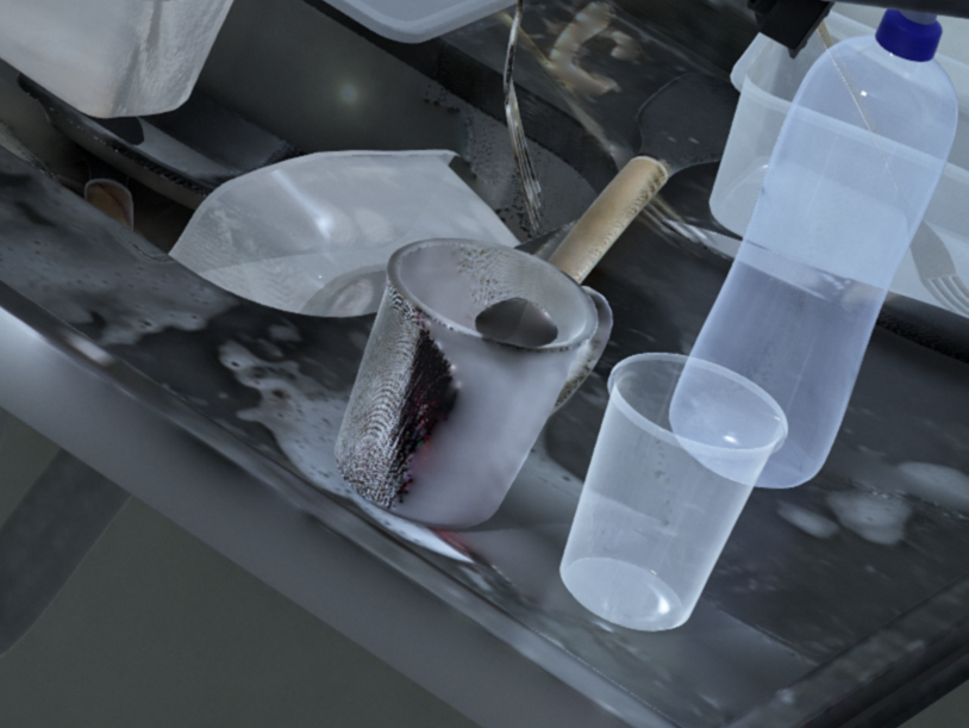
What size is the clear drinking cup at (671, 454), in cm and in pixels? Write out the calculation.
Real size: about 11.2 cm
Edges: (588, 608), (720, 365)
Size in the image = sqrt((720 - 588)^2 + (608 - 365)^2) = 277 px
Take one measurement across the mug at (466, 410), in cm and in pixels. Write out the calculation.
Real size: about 11.9 cm
Edges: (433, 526), (513, 247)
Size in the image = sqrt((513 - 433)^2 + (526 - 247)^2) = 290 px
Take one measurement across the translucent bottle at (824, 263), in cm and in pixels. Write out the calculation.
Real size: about 6.5 cm
Edges: (745, 231), (889, 289)
Size in the image = sqrt((889 - 745)^2 + (289 - 231)^2) = 155 px
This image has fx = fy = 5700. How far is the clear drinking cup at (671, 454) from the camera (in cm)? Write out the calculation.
Depth = focal length * real size / size in the image = 5700 * 11.2 / 277 = 230.5 cm
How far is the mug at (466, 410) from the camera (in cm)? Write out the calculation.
Depth = focal length * real size / size in the image = 5700 * 11.9 / 290 = 233.9 cm
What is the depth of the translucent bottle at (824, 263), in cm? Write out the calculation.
Depth = focal length * real size / size in the image = 5700 * 6.5 / 155 = 239.0 cm
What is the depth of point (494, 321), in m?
2.24
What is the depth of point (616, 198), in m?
2.57
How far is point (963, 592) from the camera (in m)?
2.37
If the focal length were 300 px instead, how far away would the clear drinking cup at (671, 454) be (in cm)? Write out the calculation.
Depth = focal length * real size / size in the image = 300 * 11.2 / 277 = 12.1 cm
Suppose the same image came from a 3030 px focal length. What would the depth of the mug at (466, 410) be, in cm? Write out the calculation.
Depth = focal length * real size / size in the image = 3030 * 11.9 / 290 = 124.3 cm
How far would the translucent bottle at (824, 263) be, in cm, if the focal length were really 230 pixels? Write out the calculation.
Depth = focal length * real size / size in the image = 230 * 6.5 / 155 = 9.6 cm
